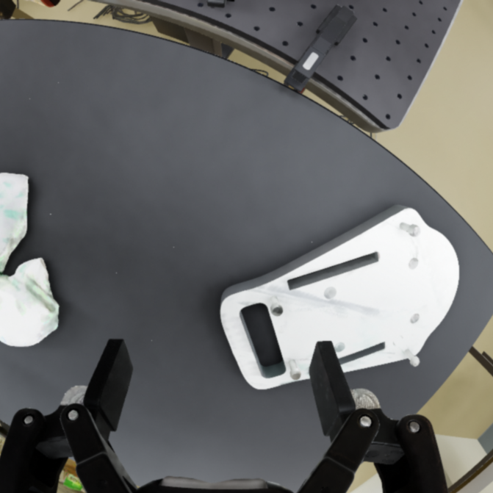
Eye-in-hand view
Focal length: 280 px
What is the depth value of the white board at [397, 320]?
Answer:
27.3 cm
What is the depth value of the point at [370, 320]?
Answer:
27.2 cm
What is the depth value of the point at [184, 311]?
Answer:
29.3 cm
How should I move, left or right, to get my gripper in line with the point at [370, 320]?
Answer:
Right
